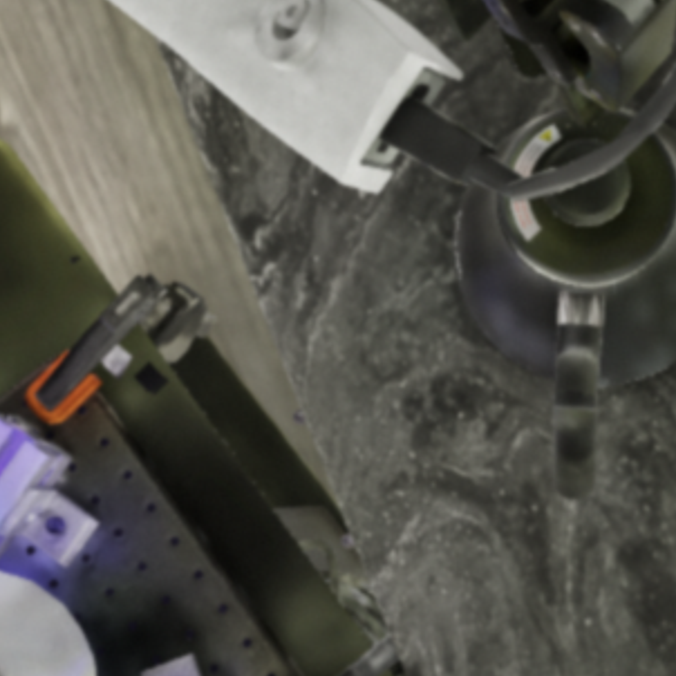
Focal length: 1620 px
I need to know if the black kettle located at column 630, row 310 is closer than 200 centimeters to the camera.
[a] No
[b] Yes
[b]
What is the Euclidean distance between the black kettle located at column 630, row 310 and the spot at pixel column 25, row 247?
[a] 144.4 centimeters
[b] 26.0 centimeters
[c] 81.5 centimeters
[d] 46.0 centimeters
[d]
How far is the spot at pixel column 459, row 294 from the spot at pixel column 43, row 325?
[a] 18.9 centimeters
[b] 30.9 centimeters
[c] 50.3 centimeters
[b]
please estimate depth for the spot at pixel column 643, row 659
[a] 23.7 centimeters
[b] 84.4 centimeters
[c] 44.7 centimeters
[b]
